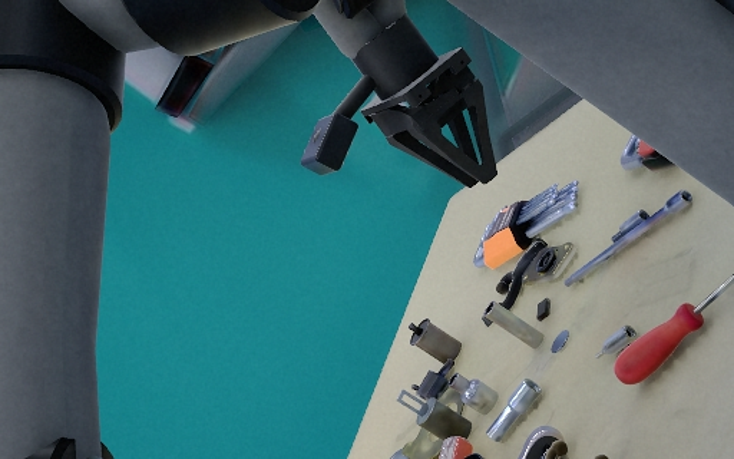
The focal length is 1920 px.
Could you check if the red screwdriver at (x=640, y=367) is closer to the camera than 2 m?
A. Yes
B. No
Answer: A.
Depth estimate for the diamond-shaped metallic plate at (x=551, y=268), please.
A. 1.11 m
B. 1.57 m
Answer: B.
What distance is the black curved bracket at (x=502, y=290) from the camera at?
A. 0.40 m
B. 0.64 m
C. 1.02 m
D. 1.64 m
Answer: D.
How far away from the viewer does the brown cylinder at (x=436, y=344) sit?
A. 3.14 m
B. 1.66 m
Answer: B.
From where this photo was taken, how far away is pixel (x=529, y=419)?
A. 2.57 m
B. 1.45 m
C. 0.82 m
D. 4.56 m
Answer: B.
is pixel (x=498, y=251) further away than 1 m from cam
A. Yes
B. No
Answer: A.
